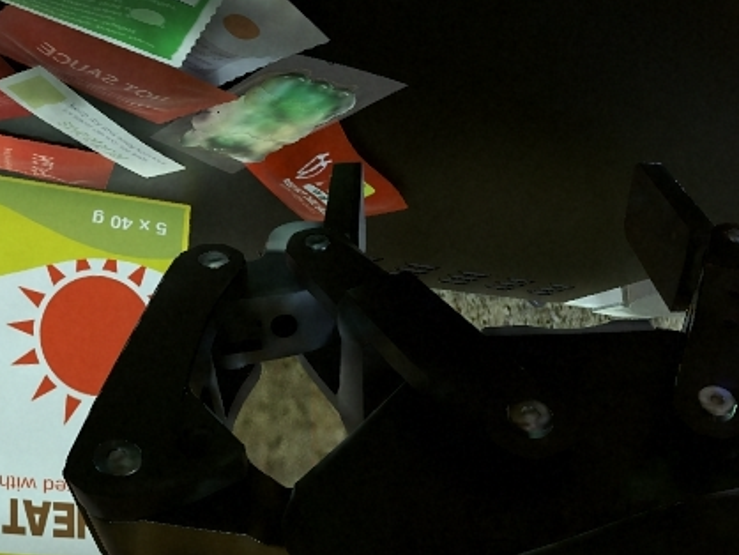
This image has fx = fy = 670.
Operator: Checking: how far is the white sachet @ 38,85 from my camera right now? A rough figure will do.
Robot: Around 16 centimeters.
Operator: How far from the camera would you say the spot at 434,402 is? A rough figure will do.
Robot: Estimated at 9 centimeters.
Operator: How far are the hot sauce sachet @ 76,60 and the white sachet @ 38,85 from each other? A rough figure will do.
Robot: It's about 2 centimeters.
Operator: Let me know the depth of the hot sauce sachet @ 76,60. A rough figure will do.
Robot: Its depth is about 15 centimeters.
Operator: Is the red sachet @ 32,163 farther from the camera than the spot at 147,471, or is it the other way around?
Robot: The red sachet @ 32,163 is further.
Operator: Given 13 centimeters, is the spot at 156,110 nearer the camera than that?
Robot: no
